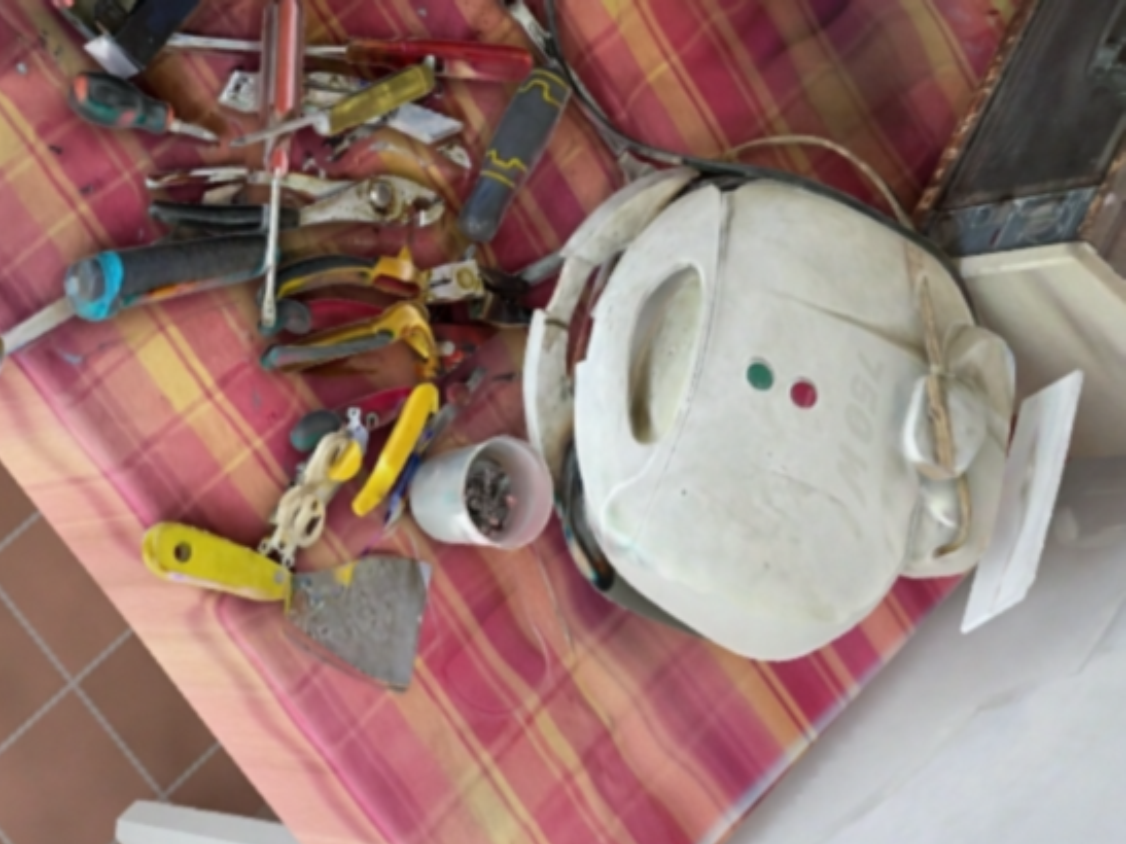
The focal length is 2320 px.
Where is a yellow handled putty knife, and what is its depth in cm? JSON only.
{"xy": [377, 641], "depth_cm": 144.2}
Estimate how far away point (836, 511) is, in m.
1.441
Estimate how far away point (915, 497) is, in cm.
147.3
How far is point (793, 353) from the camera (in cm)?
143.9
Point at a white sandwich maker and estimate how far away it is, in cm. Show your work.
Pixel: (694, 427)
Edges: (531, 327), (1047, 529)
Apparent size = sqrt((1047 - 531)**2 + (529 - 327)**2) = 554 px
True size ~ 35.8 cm
Distance = focal length * true size / apparent size = 2320 * 35.8 / 554 = 149.9 cm
